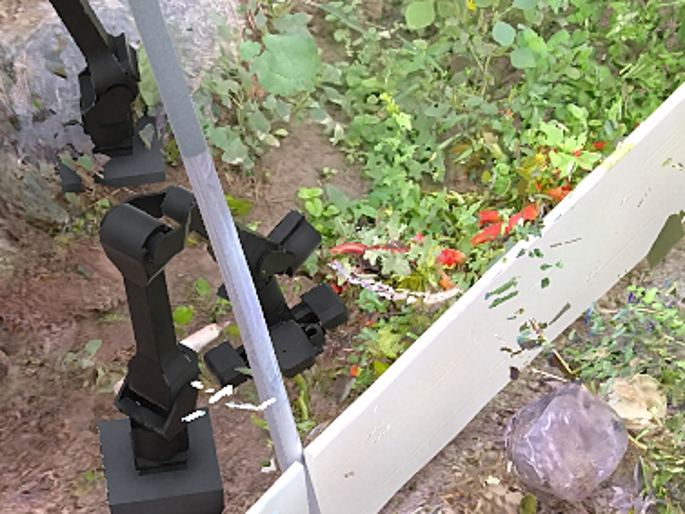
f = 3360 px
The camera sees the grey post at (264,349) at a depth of 382 centimetres.
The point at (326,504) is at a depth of 397 centimetres.
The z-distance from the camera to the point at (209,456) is 415 centimetres.
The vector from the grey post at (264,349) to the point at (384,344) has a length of 47 centimetres.
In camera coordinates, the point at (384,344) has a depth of 426 centimetres.
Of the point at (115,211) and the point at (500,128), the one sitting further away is the point at (500,128).
